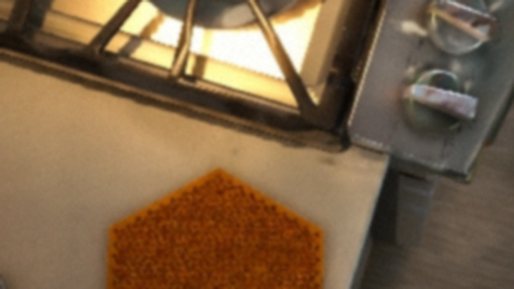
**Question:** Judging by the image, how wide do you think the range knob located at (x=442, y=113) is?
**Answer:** 0.05 m.

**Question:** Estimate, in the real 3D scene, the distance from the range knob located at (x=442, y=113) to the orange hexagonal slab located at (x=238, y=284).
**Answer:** 0.21 m.

